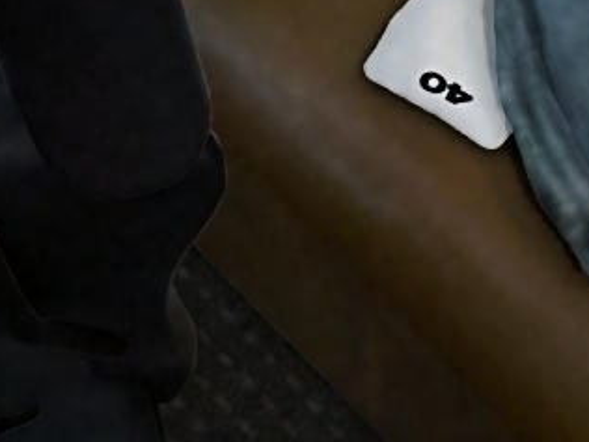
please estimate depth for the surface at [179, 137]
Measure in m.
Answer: 0.375m
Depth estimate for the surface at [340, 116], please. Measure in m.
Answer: 0.660m
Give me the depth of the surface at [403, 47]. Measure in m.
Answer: 0.654m
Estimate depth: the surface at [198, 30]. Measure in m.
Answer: 0.697m
